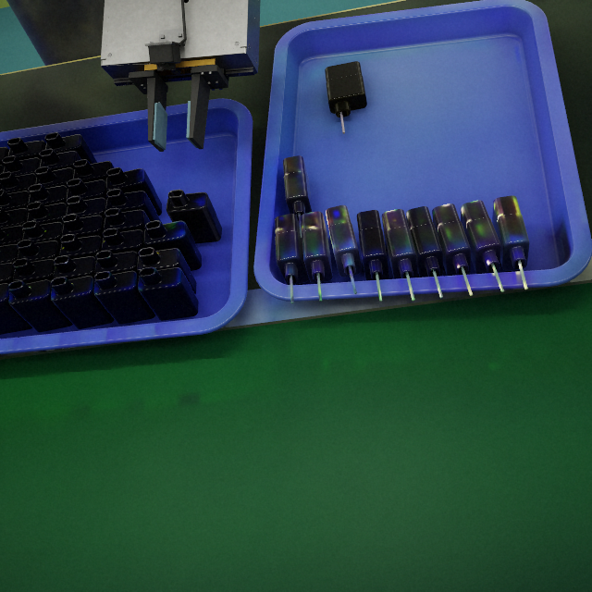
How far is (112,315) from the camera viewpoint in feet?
2.419

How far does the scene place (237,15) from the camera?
710mm

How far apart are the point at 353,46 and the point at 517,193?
29.5 centimetres

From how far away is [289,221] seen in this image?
2.374ft

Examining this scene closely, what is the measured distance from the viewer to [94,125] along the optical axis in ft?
2.856

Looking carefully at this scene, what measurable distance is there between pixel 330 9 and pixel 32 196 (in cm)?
161.9

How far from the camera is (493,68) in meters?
0.844

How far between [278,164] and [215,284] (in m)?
0.147

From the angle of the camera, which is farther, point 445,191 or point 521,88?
point 521,88

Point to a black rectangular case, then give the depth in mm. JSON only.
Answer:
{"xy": [184, 209], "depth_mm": 741}

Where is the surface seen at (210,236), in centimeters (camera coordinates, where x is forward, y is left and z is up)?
(77.7, 9.0, 6.3)

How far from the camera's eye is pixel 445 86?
33.21 inches

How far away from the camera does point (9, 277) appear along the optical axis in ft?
2.417

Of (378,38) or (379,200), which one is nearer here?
(379,200)

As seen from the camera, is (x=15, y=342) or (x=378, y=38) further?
(x=378, y=38)

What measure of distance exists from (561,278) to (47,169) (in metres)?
0.535

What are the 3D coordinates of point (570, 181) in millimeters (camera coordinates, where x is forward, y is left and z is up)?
(699, -261, 109)

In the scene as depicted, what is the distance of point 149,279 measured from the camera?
69.1cm
